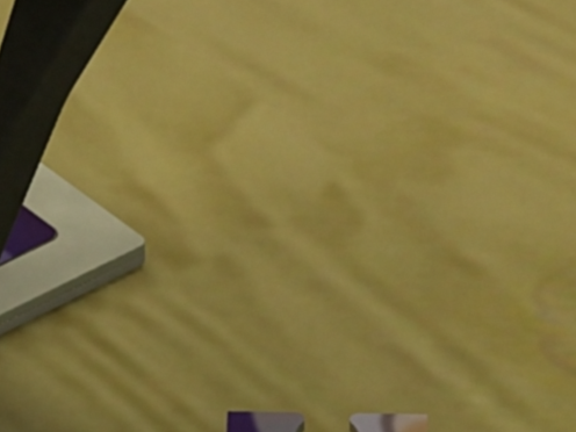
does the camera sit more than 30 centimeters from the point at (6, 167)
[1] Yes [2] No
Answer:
[1]
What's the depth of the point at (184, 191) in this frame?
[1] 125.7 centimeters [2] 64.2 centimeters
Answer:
[2]
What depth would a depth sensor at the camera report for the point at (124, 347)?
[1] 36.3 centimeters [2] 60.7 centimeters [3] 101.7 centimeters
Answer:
[2]
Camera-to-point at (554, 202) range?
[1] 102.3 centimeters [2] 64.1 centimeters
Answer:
[2]
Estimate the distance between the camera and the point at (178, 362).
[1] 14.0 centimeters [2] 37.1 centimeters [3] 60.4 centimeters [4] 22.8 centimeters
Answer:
[3]
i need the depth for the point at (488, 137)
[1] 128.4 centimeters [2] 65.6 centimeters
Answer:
[2]
